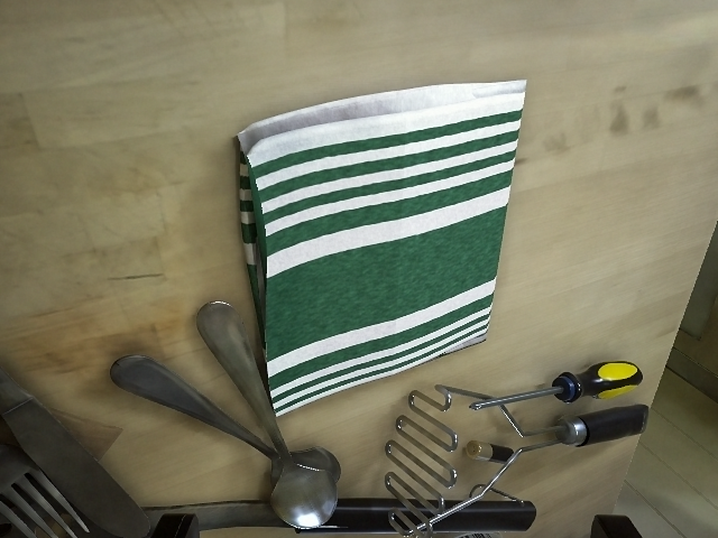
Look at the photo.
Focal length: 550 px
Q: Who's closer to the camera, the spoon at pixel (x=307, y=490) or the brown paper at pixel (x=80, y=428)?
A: The brown paper
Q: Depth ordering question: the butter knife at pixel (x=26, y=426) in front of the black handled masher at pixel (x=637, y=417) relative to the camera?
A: Yes
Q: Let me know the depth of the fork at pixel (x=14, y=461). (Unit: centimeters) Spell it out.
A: Twenty-seven centimetres
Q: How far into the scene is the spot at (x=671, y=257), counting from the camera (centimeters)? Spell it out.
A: Forty-five centimetres
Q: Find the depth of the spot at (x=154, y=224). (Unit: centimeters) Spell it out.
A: Twenty-five centimetres
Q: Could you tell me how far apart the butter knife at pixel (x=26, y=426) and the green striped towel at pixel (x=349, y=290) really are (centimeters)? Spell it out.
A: Seventeen centimetres
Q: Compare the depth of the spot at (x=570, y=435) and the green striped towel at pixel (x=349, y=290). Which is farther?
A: The spot at (x=570, y=435)
